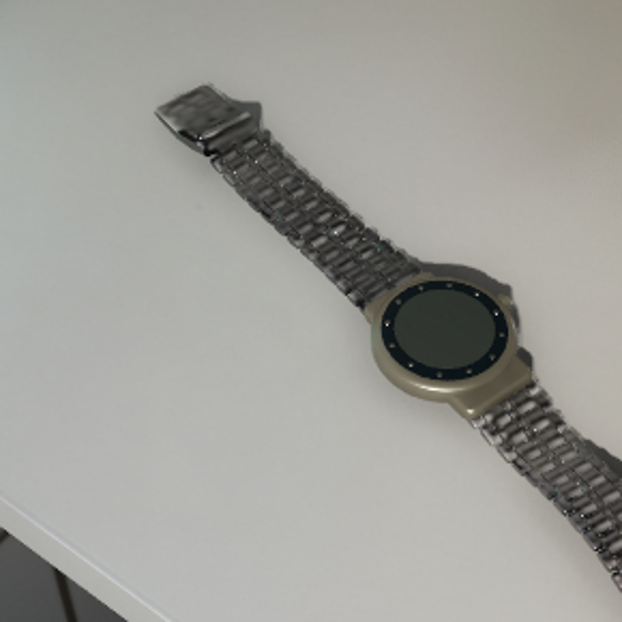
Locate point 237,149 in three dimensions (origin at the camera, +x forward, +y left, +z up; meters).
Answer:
(0.394, 0.019, 0.042)

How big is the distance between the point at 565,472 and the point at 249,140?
0.125 meters

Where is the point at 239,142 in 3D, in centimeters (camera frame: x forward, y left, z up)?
(39.5, 1.9, 4.4)

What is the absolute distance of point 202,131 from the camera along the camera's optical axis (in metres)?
0.394

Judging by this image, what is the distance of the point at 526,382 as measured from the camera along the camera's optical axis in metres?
0.346

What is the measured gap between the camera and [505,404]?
0.343 meters

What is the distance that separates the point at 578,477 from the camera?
328mm

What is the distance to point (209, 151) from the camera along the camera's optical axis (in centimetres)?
39.2

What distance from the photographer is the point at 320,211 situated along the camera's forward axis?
0.383m

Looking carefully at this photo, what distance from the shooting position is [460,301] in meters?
0.356

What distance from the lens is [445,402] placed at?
0.344m

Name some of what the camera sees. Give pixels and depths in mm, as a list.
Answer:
- silver watch [440, 363]: 344 mm
